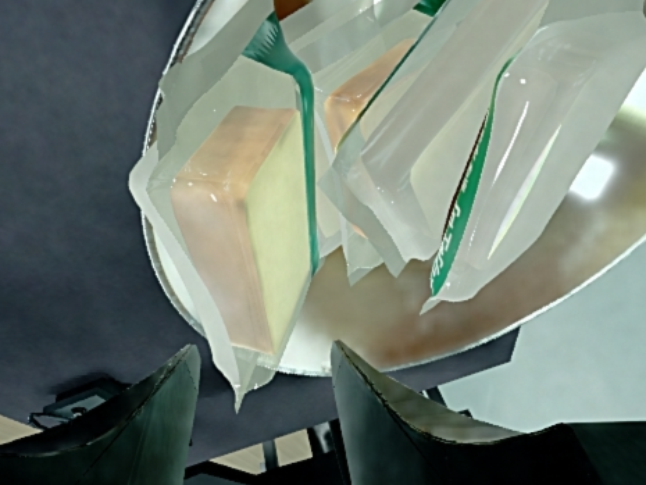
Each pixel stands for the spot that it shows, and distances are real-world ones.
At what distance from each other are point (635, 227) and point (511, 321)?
0.291 feet

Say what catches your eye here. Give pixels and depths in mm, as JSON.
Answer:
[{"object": "wrapped bread pack", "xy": [209, 146], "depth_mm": 119}]

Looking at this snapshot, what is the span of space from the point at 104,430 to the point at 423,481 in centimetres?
6.0

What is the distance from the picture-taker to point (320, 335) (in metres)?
0.294

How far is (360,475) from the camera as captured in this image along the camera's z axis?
106mm

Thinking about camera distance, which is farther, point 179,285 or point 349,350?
point 179,285

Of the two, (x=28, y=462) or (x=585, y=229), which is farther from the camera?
(x=585, y=229)

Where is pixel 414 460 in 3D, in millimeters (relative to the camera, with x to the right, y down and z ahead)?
(17, 41, 69)

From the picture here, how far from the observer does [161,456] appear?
0.304ft

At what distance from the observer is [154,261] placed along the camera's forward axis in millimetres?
168

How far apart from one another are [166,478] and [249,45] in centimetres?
15.7

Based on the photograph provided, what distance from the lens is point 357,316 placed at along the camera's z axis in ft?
1.033

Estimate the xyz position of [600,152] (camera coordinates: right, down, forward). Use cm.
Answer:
(16.5, -4.9, 27.1)

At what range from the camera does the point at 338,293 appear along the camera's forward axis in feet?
1.041

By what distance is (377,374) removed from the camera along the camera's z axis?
10.6 centimetres

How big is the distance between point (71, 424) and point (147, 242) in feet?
0.328

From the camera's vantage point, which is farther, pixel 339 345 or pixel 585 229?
pixel 585 229

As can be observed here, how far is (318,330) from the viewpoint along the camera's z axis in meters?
0.296
